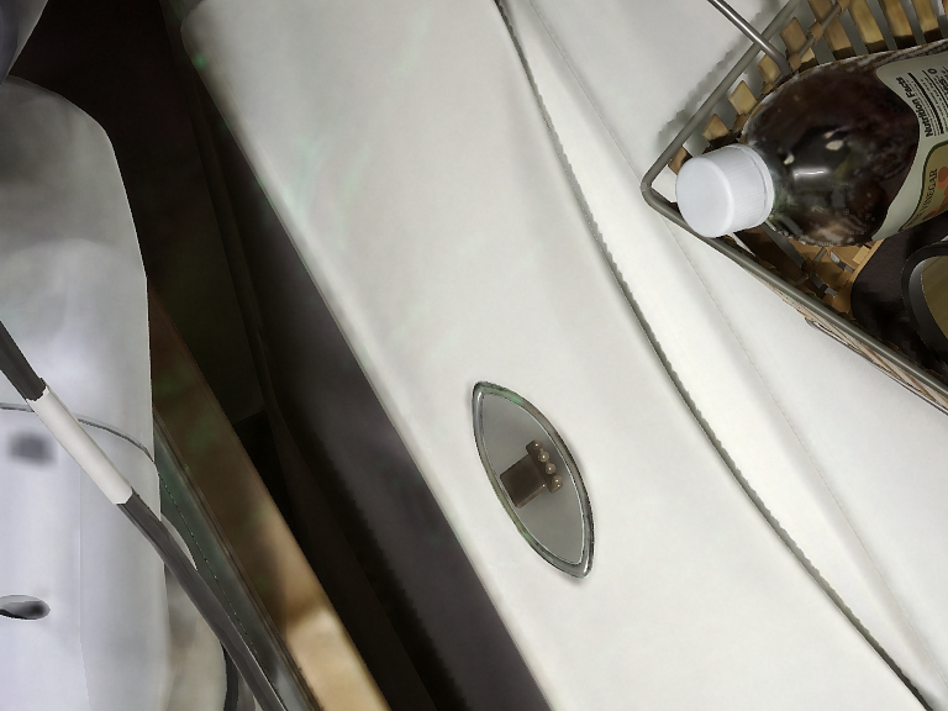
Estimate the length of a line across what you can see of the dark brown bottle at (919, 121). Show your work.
Real size ≈ 6.2 cm
Endpoints: (897, 50), (946, 209)
Size in the image = √((946 - 897)² + (209 - 50)²) = 166 px
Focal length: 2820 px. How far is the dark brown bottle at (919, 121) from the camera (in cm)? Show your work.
Distance from the camera = focal length × real size / size in the image = 2820 × 6.2 / 166 = 105.3 cm
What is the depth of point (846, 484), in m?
1.09
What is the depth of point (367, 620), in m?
1.77
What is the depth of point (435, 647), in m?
1.44
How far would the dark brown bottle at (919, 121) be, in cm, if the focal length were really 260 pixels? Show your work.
Distance from the camera = focal length × real size / size in the image = 260 × 6.2 / 166 = 9.7 cm
